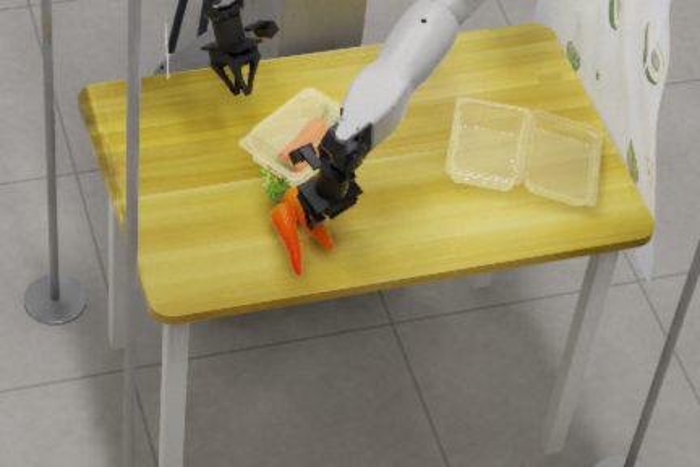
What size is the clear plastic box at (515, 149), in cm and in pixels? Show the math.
Real size ≈ 28.7 cm
Endpoints: (450, 137), (599, 166)
Apparent size = √((599 − 450)² + (166 − 137)²) = 152 px
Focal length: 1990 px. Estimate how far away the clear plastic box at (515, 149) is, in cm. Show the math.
Depth = focal length × real size / apparent size = 1990 × 28.7 / 152 = 375.7 cm
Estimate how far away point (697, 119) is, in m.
4.968
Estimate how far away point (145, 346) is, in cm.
437.1
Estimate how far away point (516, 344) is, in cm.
444.4
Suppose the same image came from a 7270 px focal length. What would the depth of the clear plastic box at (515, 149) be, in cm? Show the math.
Depth = focal length × real size / apparent size = 7270 × 28.7 / 152 = 1372.7 cm
